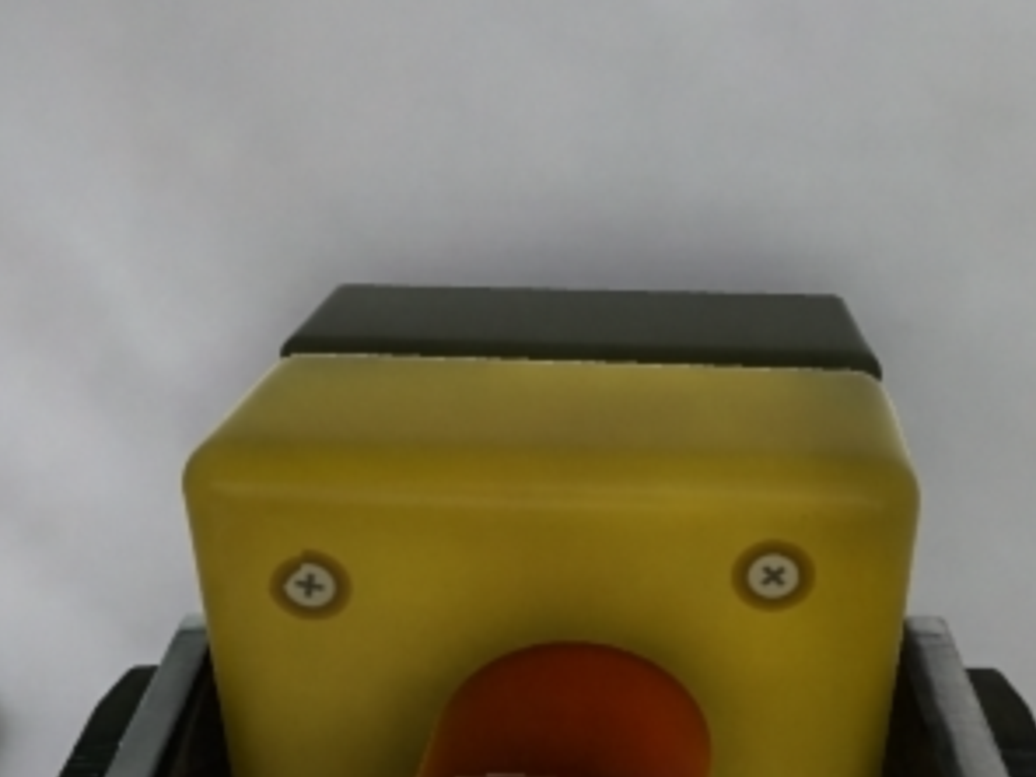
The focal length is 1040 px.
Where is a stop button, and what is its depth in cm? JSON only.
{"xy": [631, 638], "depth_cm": 10.5}
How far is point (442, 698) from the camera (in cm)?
10.8
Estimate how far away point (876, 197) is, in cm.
17.2
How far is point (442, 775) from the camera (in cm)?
9.1
